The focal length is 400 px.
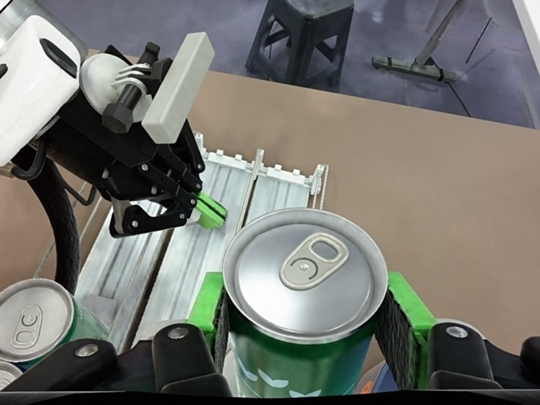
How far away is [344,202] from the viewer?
1.645 feet

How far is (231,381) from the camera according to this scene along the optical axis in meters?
0.252

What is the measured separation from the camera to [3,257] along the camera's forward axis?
0.406 metres

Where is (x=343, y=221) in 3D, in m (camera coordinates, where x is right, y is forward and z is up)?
(0.026, 0.141, -0.007)

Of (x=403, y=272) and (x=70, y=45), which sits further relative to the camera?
(x=403, y=272)

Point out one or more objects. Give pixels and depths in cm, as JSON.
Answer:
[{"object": "stool", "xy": [312, 22], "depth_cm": 142.0}, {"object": "green can", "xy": [302, 267], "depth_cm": 12.8}]

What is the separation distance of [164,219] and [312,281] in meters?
0.227

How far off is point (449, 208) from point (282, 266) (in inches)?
18.01

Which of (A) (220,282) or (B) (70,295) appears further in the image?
(B) (70,295)

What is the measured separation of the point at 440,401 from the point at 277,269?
11.3 centimetres

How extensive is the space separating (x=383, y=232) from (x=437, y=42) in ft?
5.381

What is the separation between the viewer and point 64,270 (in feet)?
1.007

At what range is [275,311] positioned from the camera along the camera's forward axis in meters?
0.118

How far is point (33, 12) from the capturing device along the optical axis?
0.783 feet

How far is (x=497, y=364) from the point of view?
3.57 inches

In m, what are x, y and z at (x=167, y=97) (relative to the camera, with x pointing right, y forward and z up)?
(-0.057, 0.223, 0.059)

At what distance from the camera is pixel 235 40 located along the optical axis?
6.380ft

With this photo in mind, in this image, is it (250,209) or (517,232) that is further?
(517,232)
